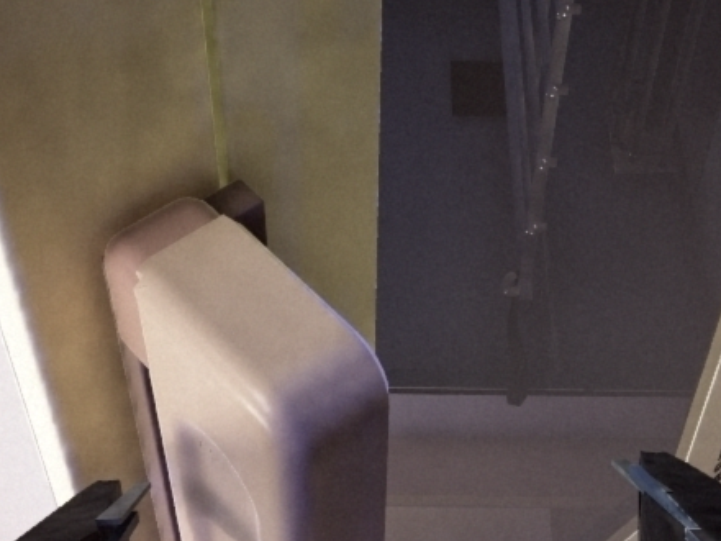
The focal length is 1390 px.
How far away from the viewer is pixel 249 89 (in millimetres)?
121

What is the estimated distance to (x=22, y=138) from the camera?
0.107 meters

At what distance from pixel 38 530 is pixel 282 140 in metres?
0.041

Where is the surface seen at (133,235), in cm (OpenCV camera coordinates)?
(-1.9, -0.3, 11.9)

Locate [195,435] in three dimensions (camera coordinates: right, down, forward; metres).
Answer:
(-0.015, 0.015, 0.127)

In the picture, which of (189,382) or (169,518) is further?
(169,518)

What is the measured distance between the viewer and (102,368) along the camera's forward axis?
0.131m

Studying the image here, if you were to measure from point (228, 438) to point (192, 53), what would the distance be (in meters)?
0.032

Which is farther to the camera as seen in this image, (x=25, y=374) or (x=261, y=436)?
(x=25, y=374)

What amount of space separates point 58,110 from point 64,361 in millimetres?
29

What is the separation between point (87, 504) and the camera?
12.6 cm

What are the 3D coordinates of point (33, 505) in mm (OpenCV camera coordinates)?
(-246, 177, 1060)

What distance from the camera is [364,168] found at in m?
0.140

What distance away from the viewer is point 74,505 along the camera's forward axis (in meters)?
0.126

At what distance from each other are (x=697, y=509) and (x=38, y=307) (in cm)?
5.9

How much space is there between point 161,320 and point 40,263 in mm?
11

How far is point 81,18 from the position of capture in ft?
0.339

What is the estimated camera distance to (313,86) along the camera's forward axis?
4.98 inches

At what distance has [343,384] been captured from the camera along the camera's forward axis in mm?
109

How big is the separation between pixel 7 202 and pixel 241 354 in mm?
22
